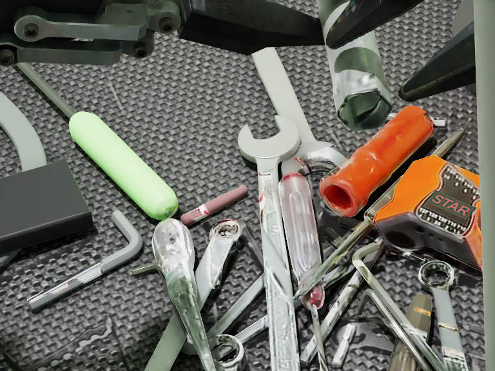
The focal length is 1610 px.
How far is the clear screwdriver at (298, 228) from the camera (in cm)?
77.9
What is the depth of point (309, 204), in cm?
76.9
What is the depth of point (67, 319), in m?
0.754
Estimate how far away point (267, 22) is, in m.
0.551
